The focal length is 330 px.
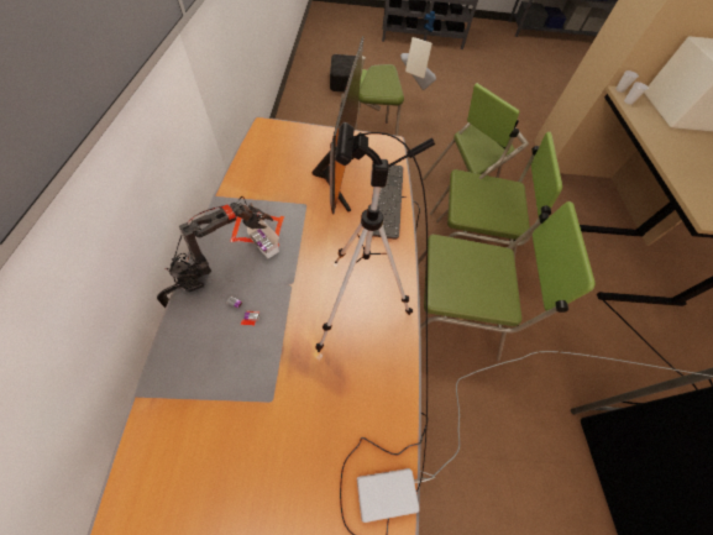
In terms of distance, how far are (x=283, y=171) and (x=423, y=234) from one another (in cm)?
115.1

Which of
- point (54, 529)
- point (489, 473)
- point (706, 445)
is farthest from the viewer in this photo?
point (489, 473)

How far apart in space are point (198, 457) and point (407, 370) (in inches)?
25.12

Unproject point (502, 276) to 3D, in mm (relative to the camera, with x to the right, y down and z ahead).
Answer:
(720, 41, 1637)

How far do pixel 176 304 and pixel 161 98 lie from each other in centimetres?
78.2

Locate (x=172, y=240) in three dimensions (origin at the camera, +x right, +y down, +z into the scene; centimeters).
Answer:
(-78.1, -11.7, 142.8)

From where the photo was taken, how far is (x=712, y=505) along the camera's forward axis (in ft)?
3.654

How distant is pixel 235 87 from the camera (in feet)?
6.447

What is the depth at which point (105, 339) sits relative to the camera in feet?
3.559

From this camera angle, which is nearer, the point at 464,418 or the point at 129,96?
the point at 129,96

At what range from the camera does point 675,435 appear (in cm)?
123.7

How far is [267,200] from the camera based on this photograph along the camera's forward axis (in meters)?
1.417

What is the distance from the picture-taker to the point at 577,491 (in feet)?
5.159

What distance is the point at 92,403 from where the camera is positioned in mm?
1054

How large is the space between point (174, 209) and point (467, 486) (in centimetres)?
179.8

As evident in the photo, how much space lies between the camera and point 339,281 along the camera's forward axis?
48.64 inches

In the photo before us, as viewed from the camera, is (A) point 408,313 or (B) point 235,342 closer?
(B) point 235,342

